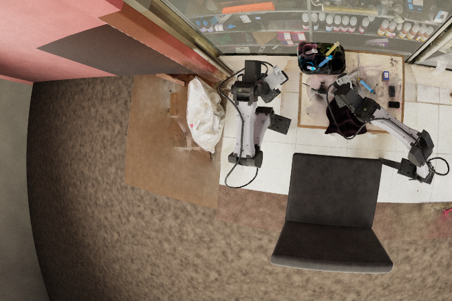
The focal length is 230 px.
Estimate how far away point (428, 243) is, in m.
1.35
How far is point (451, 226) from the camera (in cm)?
129.6
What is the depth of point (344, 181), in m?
1.21
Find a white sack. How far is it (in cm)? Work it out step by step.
Location: (208, 117)
Opposite edges: (186, 113), (225, 116)
Size in pixels = sqrt((225 - 186)^2 + (116 - 113)^2) = 39 px
Physical size ≈ 30.1 cm
Depth = focal length * physical size / size in pixels = 230 * 30.1 / 39 = 177.5 cm
